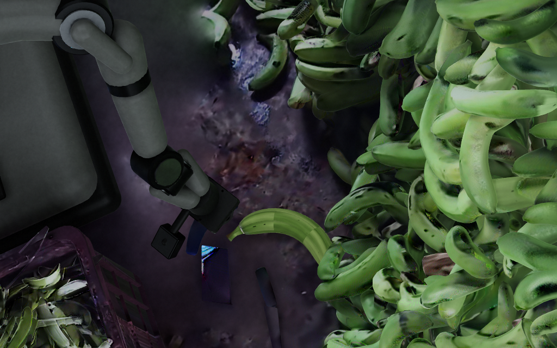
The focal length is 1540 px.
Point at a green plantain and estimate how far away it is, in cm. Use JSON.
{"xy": [304, 234], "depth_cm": 250.3}
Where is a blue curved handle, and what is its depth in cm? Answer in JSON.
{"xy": [197, 235], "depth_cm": 251.5}
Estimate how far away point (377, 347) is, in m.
2.19
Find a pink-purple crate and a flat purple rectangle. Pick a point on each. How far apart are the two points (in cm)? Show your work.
Pink-purple crate: pixel (61, 247), depth ~ 236.1 cm
Flat purple rectangle: pixel (214, 258), depth ~ 255.6 cm
Difference across the image ~ 22.8 cm
Depth difference = 255.6 - 236.1 = 19.5 cm
Total distance = sqrt(difference across the image**2 + depth difference**2) = sqrt(22.8**2 + 19.5**2) = 30.0 cm
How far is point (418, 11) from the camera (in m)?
2.10
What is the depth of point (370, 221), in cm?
238.2
